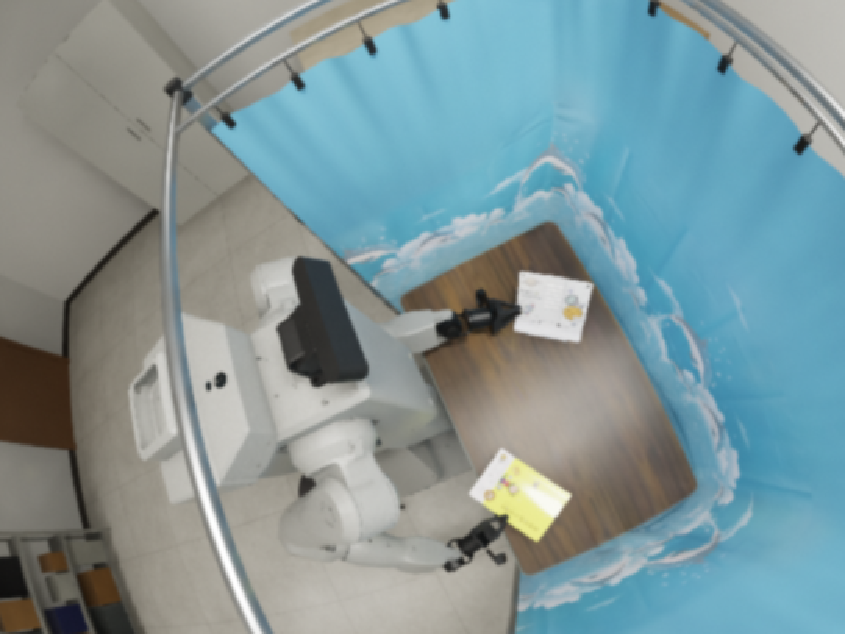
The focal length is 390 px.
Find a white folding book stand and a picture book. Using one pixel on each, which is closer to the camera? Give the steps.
White folding book stand: at (570, 316), depth ~ 113.8 cm
Picture book: at (534, 497), depth ~ 99.7 cm
Comparison: 99.7 < 113.8
Closer: picture book
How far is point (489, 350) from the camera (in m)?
1.215
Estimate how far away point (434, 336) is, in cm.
111.1
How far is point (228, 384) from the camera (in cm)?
47.6
